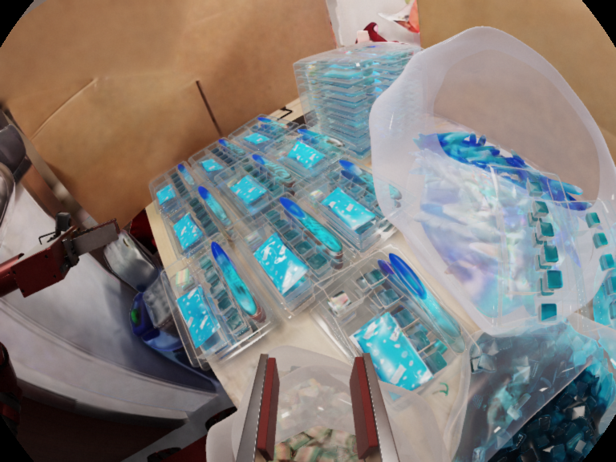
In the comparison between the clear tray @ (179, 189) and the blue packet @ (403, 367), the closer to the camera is the blue packet.
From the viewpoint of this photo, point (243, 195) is 37.8 cm away.
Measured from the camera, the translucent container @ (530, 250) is 17.5 cm away.
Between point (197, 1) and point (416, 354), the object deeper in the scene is point (197, 1).
